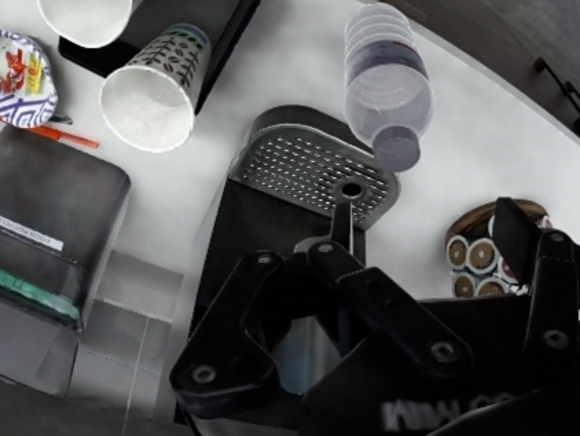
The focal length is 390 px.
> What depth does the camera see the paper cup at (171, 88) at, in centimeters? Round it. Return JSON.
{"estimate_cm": 38}
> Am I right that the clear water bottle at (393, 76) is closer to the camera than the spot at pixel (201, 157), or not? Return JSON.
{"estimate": true}
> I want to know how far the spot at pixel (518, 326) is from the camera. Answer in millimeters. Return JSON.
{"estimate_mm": 79}
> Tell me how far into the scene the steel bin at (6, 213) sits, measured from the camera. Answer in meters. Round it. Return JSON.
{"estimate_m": 0.41}
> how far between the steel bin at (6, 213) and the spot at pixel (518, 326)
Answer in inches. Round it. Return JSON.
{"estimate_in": 21}
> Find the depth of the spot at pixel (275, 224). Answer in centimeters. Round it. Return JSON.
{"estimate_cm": 47}
